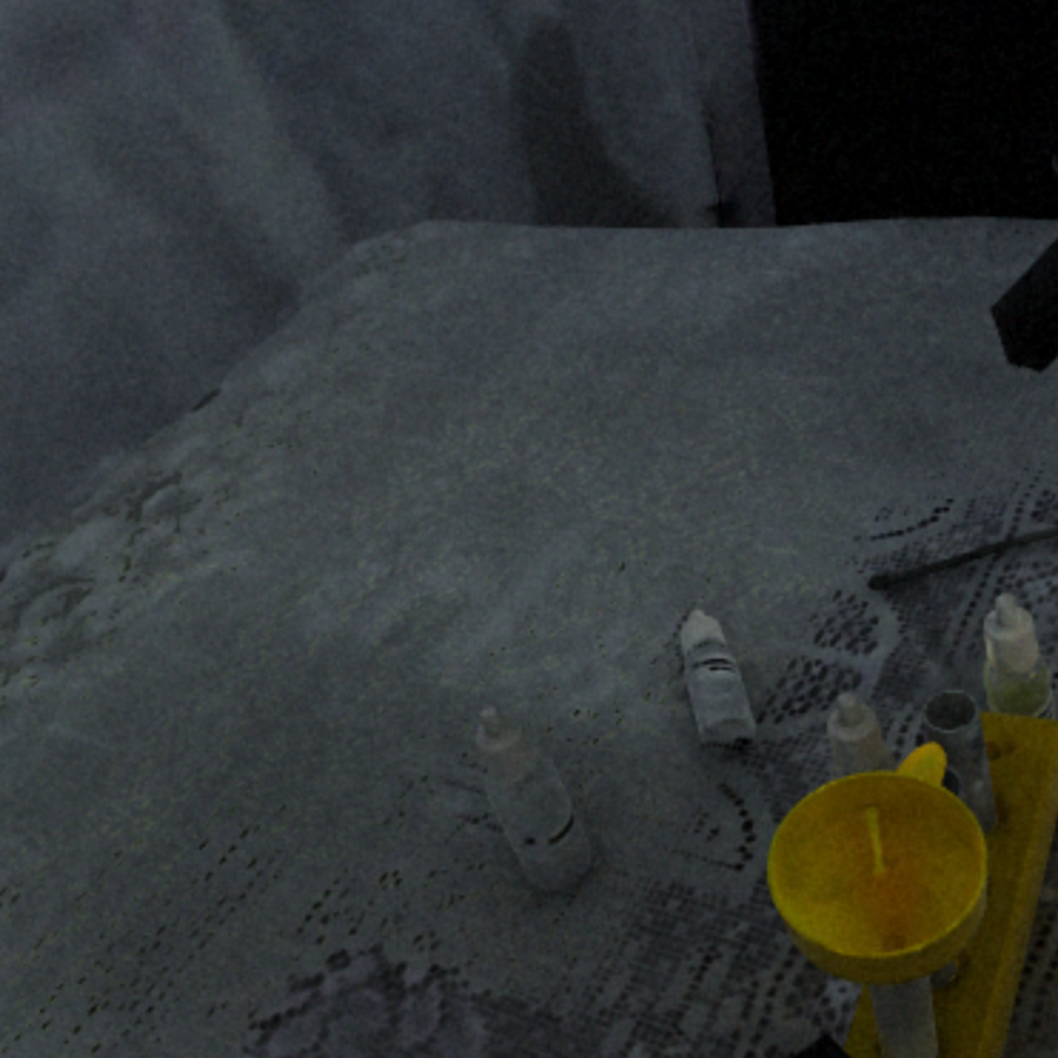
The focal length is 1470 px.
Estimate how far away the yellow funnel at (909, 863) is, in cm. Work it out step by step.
Real size: about 5.3 cm
Edges: (784, 926), (980, 828)
Size in the image = sqrt((980 - 784)^2 + (926 - 828)^2) = 219 px
Depth = focal length * real size / size in the image = 1470 * 5.3 / 219 = 35.6 cm
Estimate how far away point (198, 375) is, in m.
1.097
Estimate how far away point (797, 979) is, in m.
0.491
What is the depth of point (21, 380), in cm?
95.4
